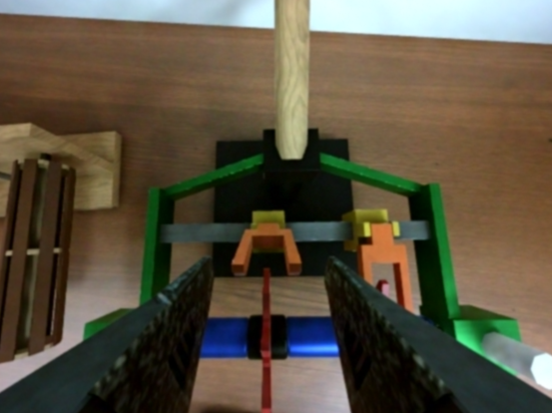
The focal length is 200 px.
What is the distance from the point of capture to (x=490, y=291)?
25.7cm

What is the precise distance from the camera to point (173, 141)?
28.0 centimetres

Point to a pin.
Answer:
[544, 370]

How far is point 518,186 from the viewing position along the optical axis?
283 millimetres

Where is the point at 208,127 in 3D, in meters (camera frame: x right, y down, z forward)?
(-0.101, -0.115, 0.286)

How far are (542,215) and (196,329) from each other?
0.429 m

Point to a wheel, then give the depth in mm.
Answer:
(264, 346), 89 mm

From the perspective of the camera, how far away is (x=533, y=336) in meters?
0.249

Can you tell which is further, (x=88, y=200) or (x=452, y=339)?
(x=88, y=200)

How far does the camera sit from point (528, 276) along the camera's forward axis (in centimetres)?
26.2

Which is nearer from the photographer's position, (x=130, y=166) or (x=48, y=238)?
(x=48, y=238)

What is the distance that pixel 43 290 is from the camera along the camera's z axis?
0.167 metres

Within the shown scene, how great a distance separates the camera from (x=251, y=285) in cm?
24.9

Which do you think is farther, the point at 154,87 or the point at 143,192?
the point at 154,87

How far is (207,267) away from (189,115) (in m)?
0.276

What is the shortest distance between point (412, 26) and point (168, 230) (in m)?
0.433

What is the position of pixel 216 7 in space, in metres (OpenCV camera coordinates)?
(-0.091, -0.293, 0.294)

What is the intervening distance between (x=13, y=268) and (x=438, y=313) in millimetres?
326

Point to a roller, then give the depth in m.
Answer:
(15, 324), 0.153 m

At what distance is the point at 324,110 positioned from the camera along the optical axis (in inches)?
11.63
